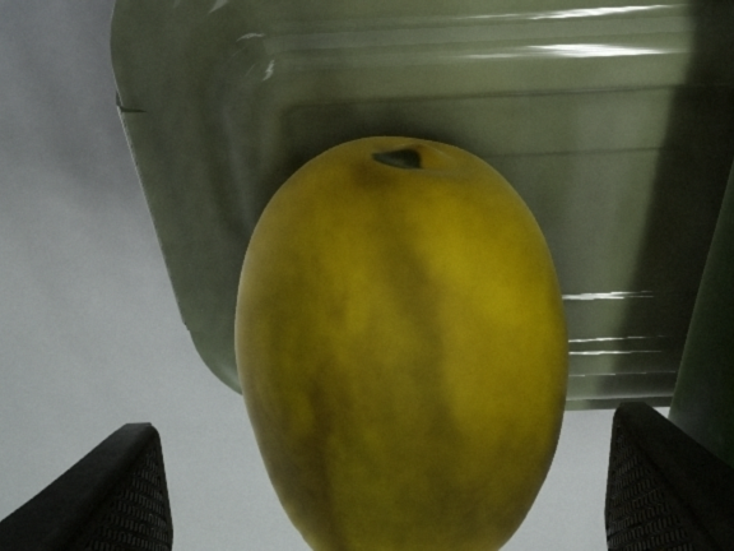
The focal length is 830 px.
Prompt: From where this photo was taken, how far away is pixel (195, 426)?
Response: It's about 26.1 cm away.

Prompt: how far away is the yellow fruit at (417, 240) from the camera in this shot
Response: I'd say 9.4 cm.

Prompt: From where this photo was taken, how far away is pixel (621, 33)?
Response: Somewhere near 11.1 cm.

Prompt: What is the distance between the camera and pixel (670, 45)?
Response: Depth: 11.1 cm.

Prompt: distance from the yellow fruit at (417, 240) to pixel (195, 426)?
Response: Straight line: 18.5 cm.

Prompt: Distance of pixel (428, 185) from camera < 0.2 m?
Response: Yes.

